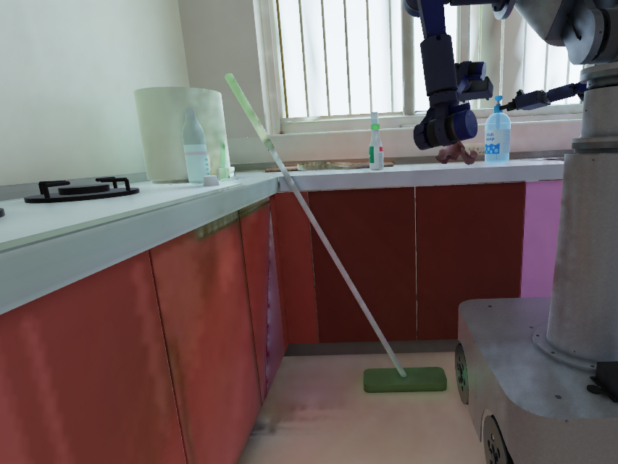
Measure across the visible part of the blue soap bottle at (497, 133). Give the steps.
Real span ≈ 27.6 cm
Opposite edges: (497, 95), (497, 163)
Apparent span = 163 - 95 = 68 px
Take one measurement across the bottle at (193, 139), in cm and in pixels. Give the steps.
Real span ≈ 22.4 cm
Opposite edges: (189, 109), (200, 183)
Apparent span = sqrt((200 - 189)^2 + (183 - 109)^2) = 75 px
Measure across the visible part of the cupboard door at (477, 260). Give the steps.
Real span ≈ 39.5 cm
Opposite edges: (416, 261), (520, 260)
Apparent span = sqrt((520 - 416)^2 + (261 - 260)^2) = 104 px
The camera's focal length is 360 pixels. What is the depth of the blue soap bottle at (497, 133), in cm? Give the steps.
Distance = focal length * real span / apparent span = 360 * 27.6 / 68 = 146.1 cm
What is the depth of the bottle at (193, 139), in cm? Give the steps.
Distance = focal length * real span / apparent span = 360 * 22.4 / 75 = 107.5 cm
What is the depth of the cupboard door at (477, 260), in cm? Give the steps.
Distance = focal length * real span / apparent span = 360 * 39.5 / 104 = 136.7 cm
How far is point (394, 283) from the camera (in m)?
1.422
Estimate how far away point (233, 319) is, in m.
0.931
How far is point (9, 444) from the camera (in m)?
0.361
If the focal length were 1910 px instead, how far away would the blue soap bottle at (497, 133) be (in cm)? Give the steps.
Distance = focal length * real span / apparent span = 1910 * 27.6 / 68 = 775.2 cm
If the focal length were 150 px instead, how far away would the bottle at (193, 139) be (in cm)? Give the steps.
Distance = focal length * real span / apparent span = 150 * 22.4 / 75 = 44.8 cm
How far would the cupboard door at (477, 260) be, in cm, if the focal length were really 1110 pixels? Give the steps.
Distance = focal length * real span / apparent span = 1110 * 39.5 / 104 = 421.6 cm
